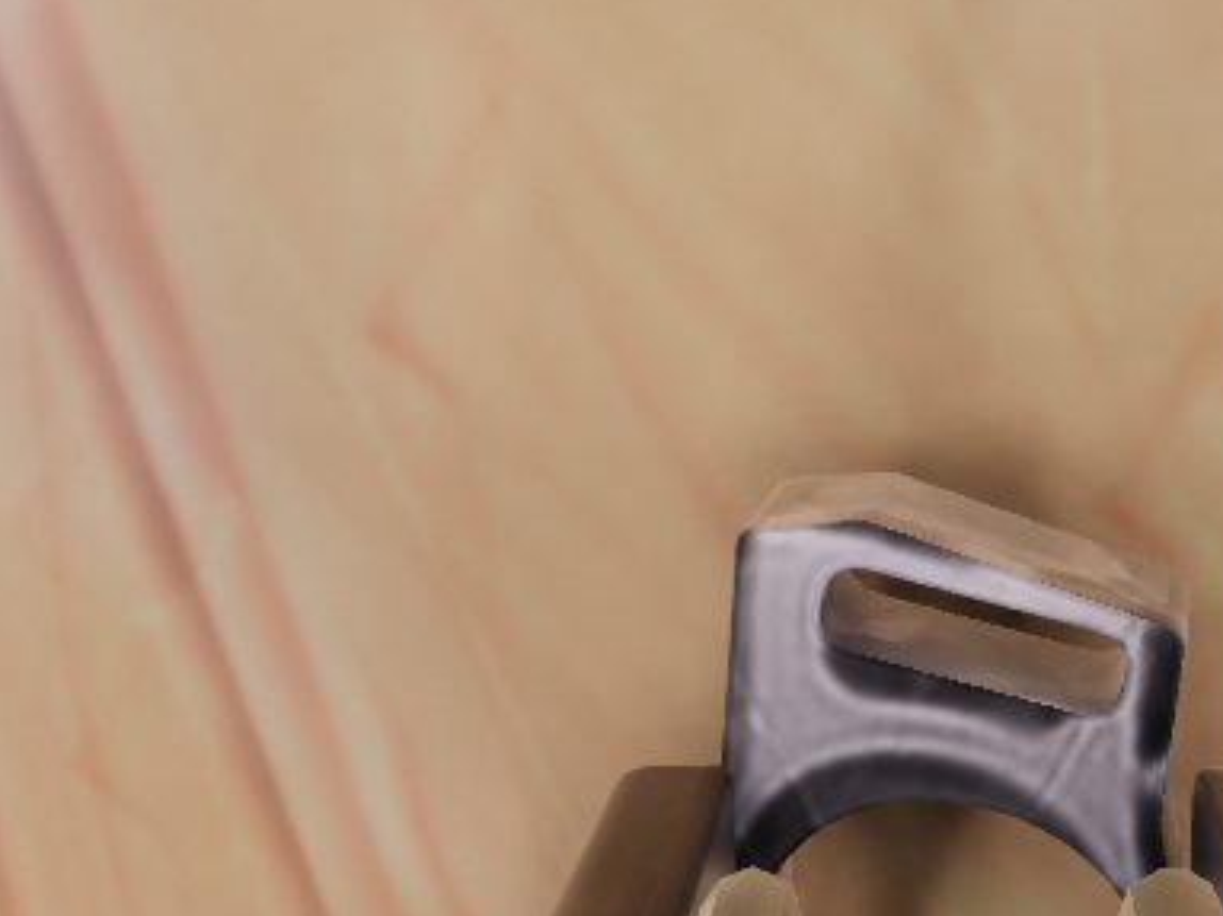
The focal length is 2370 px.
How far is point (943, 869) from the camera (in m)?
0.162
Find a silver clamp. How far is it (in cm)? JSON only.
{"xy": [825, 684], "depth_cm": 13.3}
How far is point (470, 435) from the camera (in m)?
0.156
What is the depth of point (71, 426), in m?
0.156
